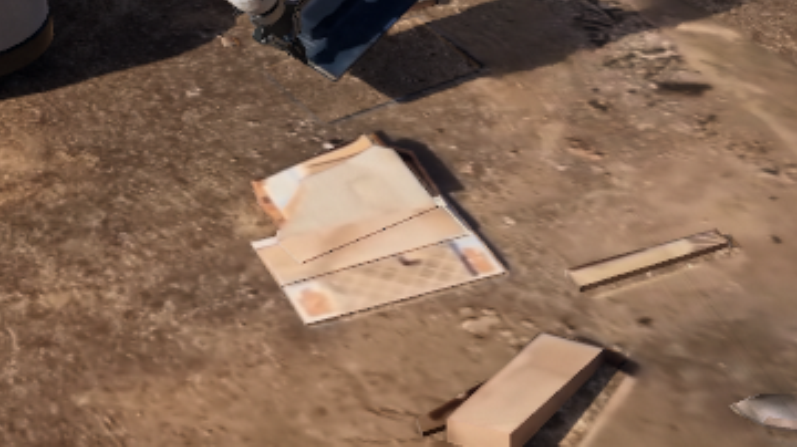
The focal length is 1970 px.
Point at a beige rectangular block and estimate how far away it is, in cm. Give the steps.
Pixel: (539, 372)
Edge pixels: (500, 368), (549, 417)
Apparent span = sqrt((549 - 500)^2 + (417 - 368)^2) = 69 px
True span ≈ 9.9 cm
Depth = focal length * true span / apparent span = 1970 * 9.9 / 69 = 282.7 cm
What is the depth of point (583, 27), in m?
3.54
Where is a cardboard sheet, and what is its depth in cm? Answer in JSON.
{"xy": [273, 204], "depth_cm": 311.7}
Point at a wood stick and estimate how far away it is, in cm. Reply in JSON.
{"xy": [678, 253], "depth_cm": 294.2}
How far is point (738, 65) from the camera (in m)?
3.40
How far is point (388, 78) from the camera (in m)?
3.43
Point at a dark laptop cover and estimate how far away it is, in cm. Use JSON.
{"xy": [342, 16], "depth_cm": 337.0}
